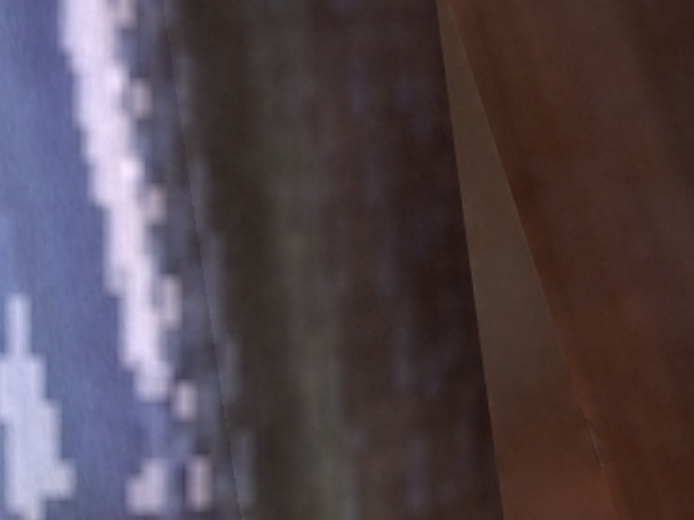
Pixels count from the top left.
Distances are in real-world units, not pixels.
Please estimate how far point 200,385 lies from point 449,481.

3 centimeters

how far is it point 472,441 to point 132,413

4 centimeters

Tell me if point 566,44 is beyond 30 centimeters from the camera. Yes or no?

yes

